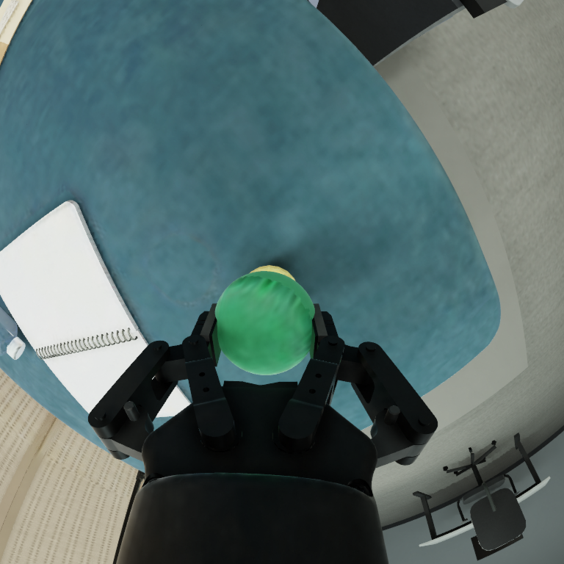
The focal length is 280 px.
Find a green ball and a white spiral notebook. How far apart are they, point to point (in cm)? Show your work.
Green ball: at (269, 302), depth: about 14.2 cm
White spiral notebook: at (45, 272), depth: about 23.0 cm
Offset in the image plane: about 24.9 cm
Depth offset = 23.0 - 14.2 = 8.8 cm
Straight-line distance = sqrt(offset in the image plane^2 + depth offset^2) = sqrt(24.9^2 + 8.8^2) = 26.4 cm
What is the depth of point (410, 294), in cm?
24.9
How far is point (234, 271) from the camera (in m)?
0.239
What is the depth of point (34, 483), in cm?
50.8
